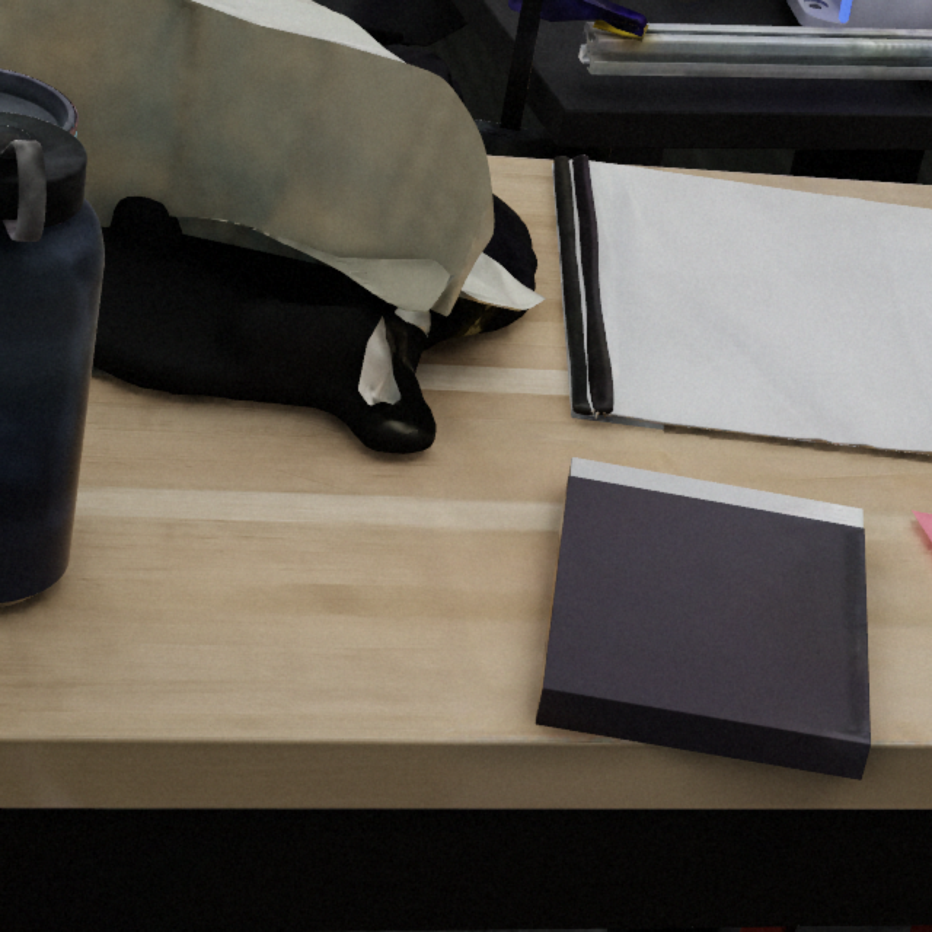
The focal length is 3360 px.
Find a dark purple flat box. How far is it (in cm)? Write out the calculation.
Location: (782, 666)
Opposite edges: (552, 590), (867, 644)
Span in pixels = √((867 − 552)² + (644 − 590)²) = 320 px
True span ≈ 15.0 cm
Distance = focal length × true span / span in pixels = 3360 × 15.0 / 320 = 157.5 cm
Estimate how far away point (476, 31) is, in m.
2.191
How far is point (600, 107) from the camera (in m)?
2.073
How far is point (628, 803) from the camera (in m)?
1.520
